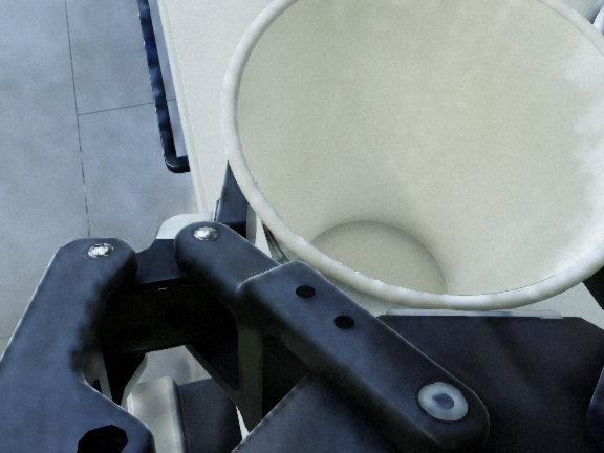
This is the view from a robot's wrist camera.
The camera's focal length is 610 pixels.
In this picture, how far from the camera is the point at (x=428, y=223) in millimetres?
Estimated at 220 mm.
Tell me the distance from the viewpoint to the point at (x=258, y=319). Use millimetres.
Somewhere near 94 mm.
So how far away from us is the point at (x=96, y=446) in this picture in millimetres?
Its depth is about 75 mm.
If I'm looking through this camera, how far away is the point at (x=531, y=203) in millimetres?
It's roughly 166 mm from the lens.
Depth reading at the point at (x=536, y=244) in millimetres?
Maybe 158 mm.
What distance is the point at (x=425, y=44) from the camera at in millimetres?
About 162 mm.
What's the distance from my viewpoint to the point at (x=73, y=367) in millimetres?
About 82 mm.
how far between the point at (x=73, y=367) and the point at (x=536, y=244)
Use millimetres.
It comes to 119 mm.
